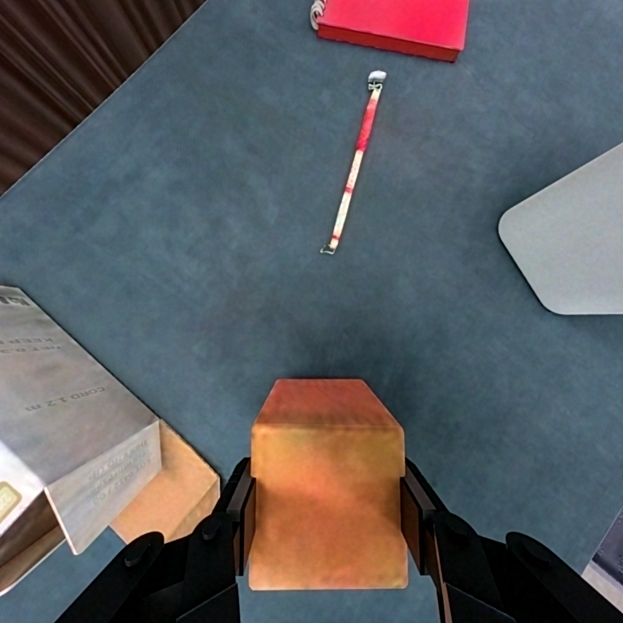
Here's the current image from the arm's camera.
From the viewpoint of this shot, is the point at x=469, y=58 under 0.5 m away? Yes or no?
Yes.
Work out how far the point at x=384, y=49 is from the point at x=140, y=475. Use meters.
0.497 m.
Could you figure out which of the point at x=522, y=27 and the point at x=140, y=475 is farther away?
The point at x=522, y=27.
